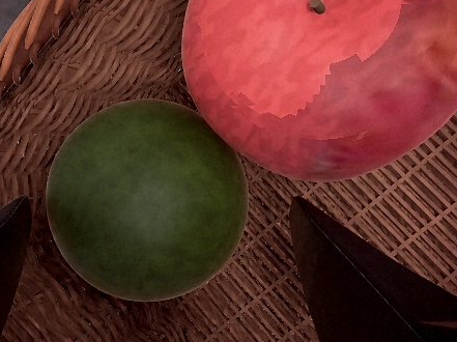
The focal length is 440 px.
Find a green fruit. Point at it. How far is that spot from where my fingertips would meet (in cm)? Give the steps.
Where the fingertips would meet: pixel (160, 211), depth ≈ 13.3 cm
Green fruit: pixel (182, 216), depth ≈ 11.6 cm
Forward = object depth - fingertip depth = 11.6 - 13.3 = -1.7 cm
Right of the fingertips ≈ 0.6 cm
Down from the fingertips ≈ 0.0 cm
Total distance = sqrt(forward^2 + right^2 + down^2) = sqrt((-1.7)^2 + 0.6^2 + 0.0^2) = 1.8 cm
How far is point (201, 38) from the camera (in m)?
0.100
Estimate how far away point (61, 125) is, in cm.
15.9
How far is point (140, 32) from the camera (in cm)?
14.5
